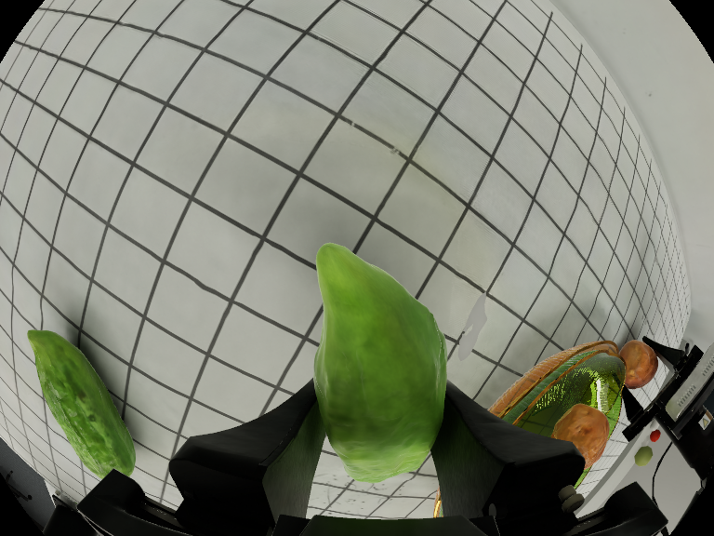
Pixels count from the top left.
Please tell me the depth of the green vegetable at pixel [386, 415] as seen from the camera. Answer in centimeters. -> 6.4
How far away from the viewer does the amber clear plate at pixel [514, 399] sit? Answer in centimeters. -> 16.0
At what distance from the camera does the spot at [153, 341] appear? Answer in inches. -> 5.5
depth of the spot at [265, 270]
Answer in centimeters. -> 14.8
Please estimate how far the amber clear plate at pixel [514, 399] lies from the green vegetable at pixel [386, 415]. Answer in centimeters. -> 14.9
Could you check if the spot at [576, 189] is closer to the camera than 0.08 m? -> Nope
